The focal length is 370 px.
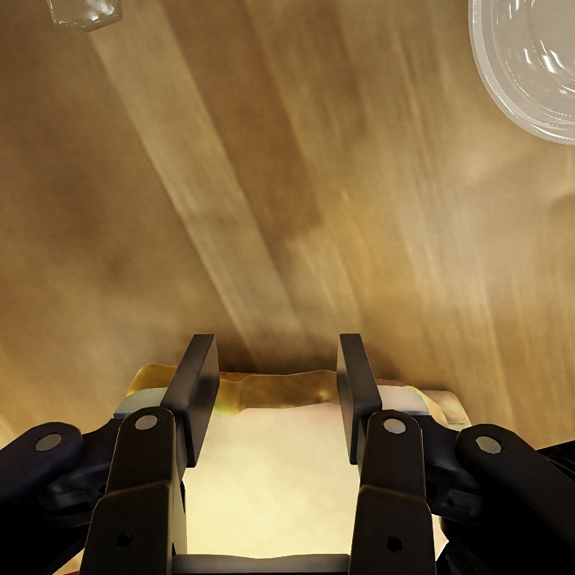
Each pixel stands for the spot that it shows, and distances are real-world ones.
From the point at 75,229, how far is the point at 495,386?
20.2 cm

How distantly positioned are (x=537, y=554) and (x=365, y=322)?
0.335ft

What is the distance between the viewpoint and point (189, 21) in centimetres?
12.5

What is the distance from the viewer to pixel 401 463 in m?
0.072

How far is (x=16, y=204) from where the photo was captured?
149 millimetres

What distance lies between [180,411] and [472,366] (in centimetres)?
14.0

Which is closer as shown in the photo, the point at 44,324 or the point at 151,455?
the point at 151,455

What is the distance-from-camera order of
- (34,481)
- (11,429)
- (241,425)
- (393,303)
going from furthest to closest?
(11,429)
(393,303)
(241,425)
(34,481)

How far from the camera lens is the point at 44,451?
0.075 m

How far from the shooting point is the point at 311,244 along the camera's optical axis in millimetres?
153

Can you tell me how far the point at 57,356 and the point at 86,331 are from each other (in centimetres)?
2.1

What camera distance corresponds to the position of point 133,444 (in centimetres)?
7.7

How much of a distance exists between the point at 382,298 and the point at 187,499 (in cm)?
11.8

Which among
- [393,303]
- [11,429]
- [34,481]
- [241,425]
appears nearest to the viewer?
[34,481]

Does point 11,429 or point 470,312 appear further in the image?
point 11,429

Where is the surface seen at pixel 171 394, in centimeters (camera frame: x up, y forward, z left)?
(-2.7, 9.5, 3.0)

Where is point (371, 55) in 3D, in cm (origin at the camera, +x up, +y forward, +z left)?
(8.0, 12.8, -2.9)

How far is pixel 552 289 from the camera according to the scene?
6.22 inches

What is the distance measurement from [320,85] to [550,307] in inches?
5.30

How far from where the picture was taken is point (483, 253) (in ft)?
0.501

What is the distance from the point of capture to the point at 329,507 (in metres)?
0.153

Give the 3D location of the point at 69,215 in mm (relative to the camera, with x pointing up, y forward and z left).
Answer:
(29, 150, 88)
